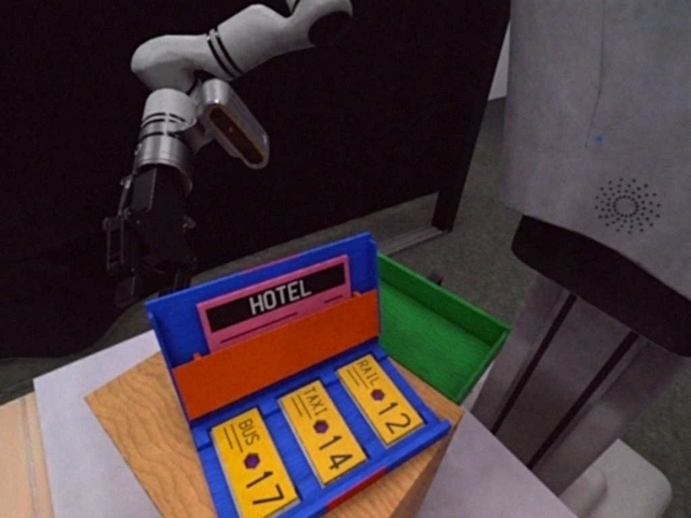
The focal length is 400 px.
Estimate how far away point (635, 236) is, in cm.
27.2
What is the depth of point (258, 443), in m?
0.298
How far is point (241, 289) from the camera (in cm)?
28.6
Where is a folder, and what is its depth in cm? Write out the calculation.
Pixel: (172, 318)
Opposite edges: (263, 265), (345, 501)
Apparent size = √((345 - 263)² + (501 - 265)²) = 250 px
Actual size ≈ 17.2 cm
Distance = focal length × actual size / apparent size = 400 × 17.2 / 250 = 27.5 cm
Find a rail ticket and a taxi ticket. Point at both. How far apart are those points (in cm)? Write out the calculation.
Rail ticket: at (363, 381), depth ≈ 34.4 cm
Taxi ticket: at (305, 406), depth ≈ 32.3 cm
Offset across the image ≈ 5.0 cm
Depth offset = 34.4 - 32.3 = 2.1 cm
Distance = √(offset across the image² + depth offset²) = √(5.0² + 2.1²) = 5.4 cm
